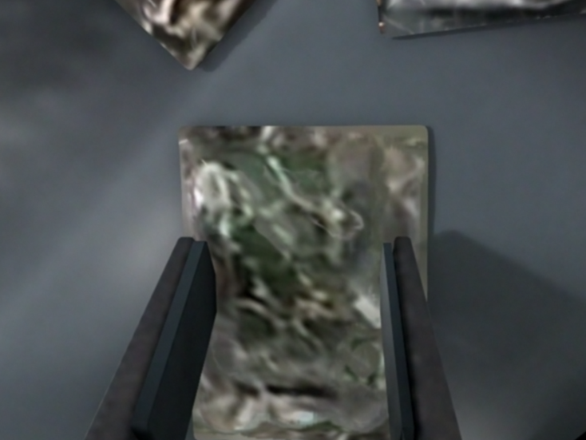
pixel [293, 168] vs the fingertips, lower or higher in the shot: Higher.
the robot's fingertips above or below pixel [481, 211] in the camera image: Below.
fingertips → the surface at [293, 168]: 2.6 centimetres.
